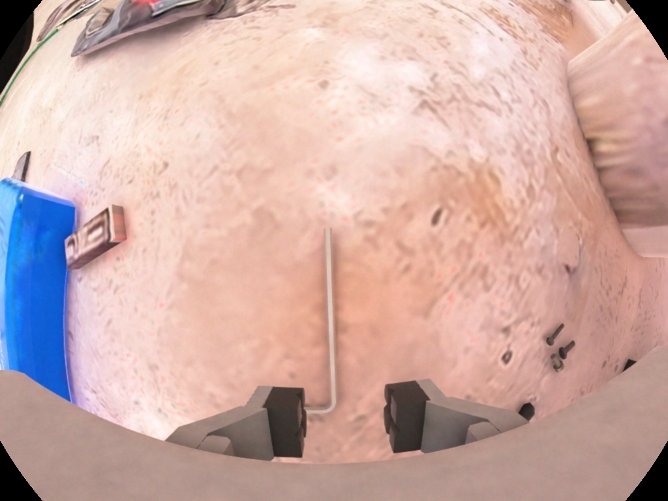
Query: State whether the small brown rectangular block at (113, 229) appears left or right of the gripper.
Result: left
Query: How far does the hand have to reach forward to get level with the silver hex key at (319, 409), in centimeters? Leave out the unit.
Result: 4.9
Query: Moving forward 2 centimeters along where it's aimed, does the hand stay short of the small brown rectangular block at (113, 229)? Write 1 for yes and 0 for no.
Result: 1
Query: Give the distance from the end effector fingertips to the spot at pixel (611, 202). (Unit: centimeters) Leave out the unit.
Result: 26.9
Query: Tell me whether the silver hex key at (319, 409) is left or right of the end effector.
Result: left
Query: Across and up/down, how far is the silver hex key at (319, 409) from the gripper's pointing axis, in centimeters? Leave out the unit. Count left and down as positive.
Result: [1.1, 3.2]
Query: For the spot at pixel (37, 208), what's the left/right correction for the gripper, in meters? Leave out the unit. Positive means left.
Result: 0.219
